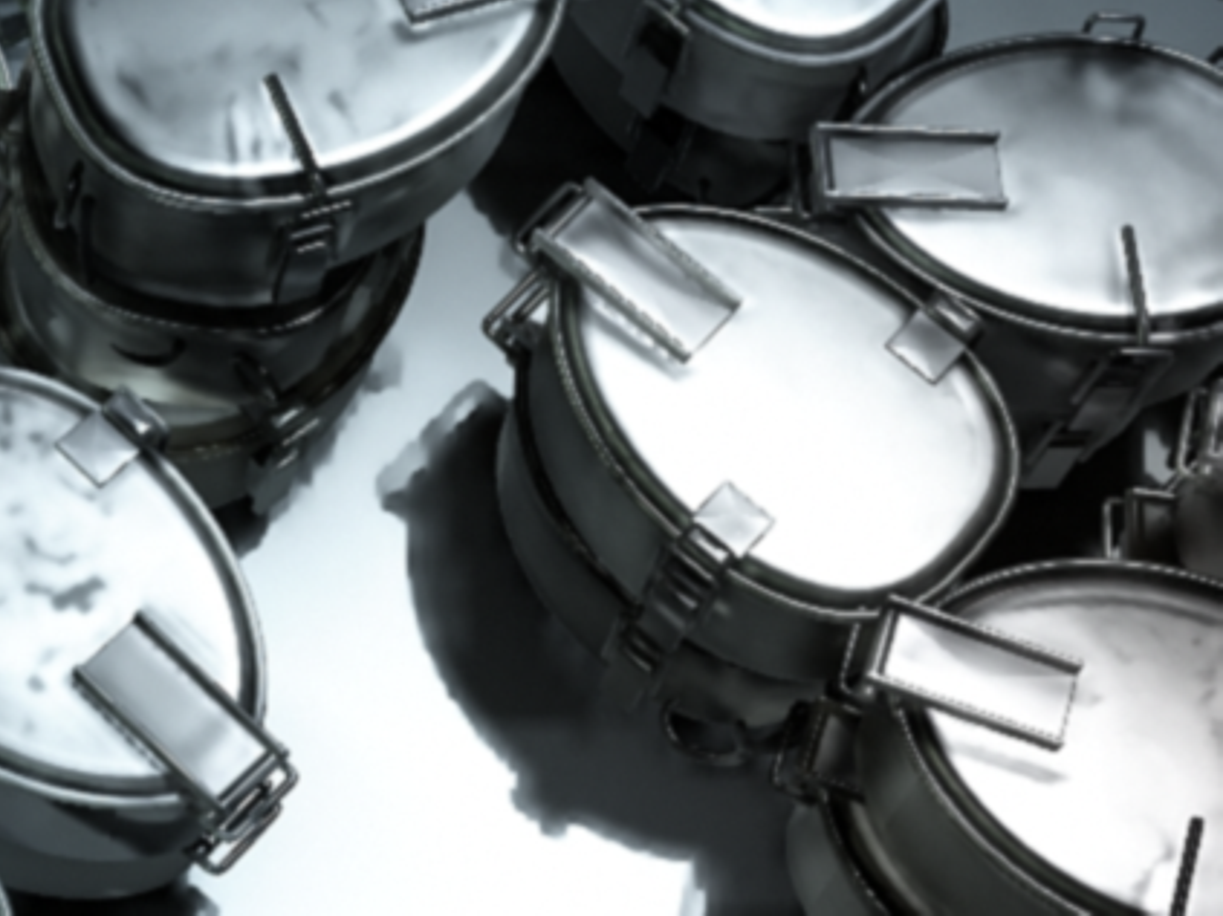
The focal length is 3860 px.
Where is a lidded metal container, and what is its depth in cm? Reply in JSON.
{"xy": [420, 24], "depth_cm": 118.4}
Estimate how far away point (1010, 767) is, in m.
1.180
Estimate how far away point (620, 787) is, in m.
1.304
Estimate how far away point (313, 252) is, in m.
1.177
